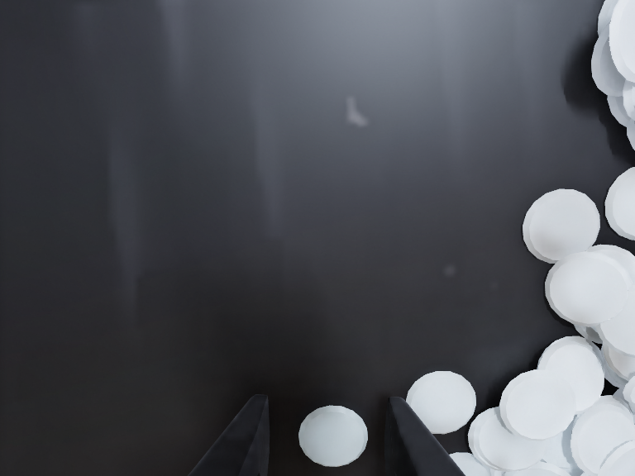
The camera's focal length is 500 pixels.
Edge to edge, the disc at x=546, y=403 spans 1.6 cm.
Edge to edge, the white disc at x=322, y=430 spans 1.6 cm.
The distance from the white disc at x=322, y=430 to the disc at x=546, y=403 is 4.8 cm.
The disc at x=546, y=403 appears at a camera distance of 10.5 cm.
